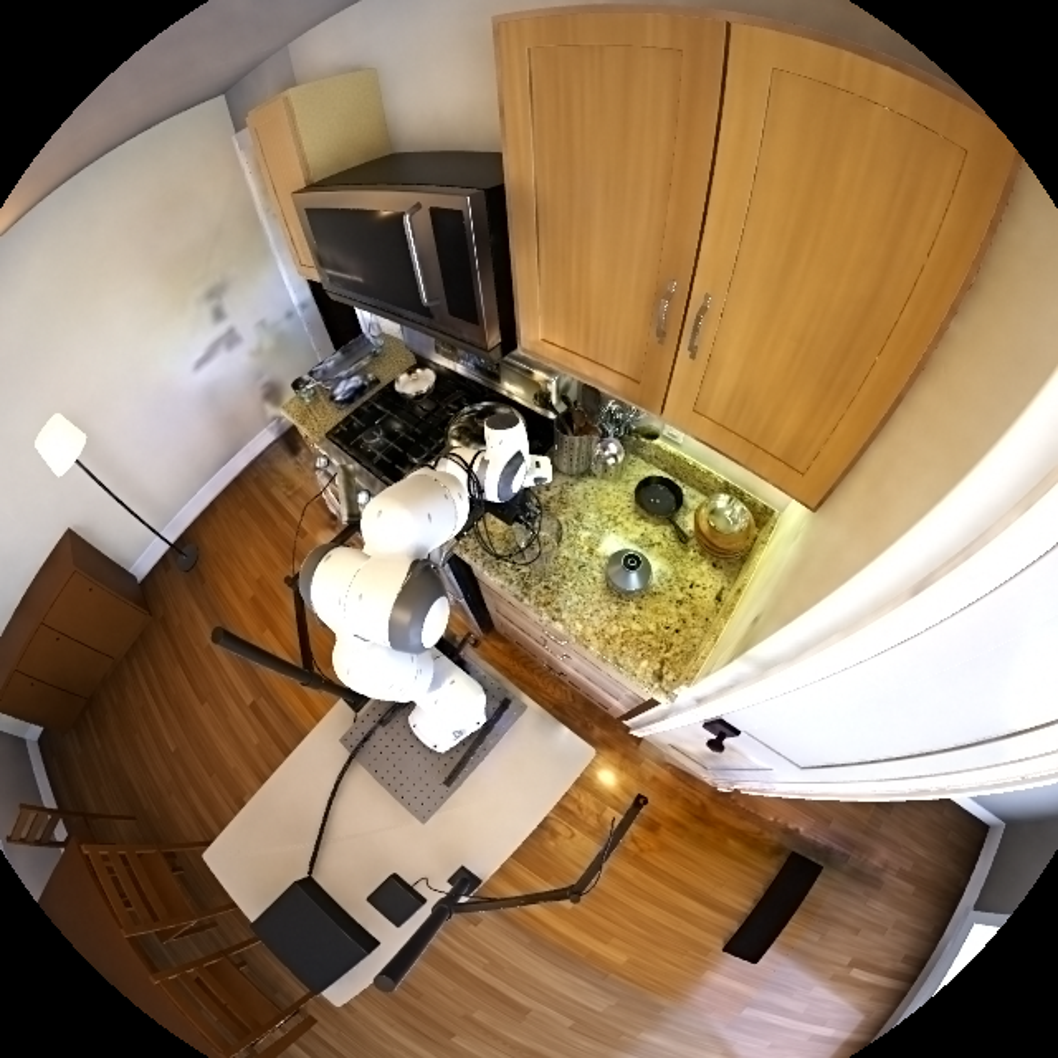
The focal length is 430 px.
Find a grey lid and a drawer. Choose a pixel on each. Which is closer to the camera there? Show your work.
Grey lid: at (617, 571), depth ≈ 113.0 cm
Drawer: at (569, 680), depth ≈ 172.6 cm
Compare the depths: 113.0 < 172.6
Closer: grey lid
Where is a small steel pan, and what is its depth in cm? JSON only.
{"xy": [422, 386], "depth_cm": 159.6}
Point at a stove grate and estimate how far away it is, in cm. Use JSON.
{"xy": [376, 395], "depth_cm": 160.9}
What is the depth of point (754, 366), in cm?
59.2
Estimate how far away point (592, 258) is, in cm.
63.6
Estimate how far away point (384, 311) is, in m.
1.038
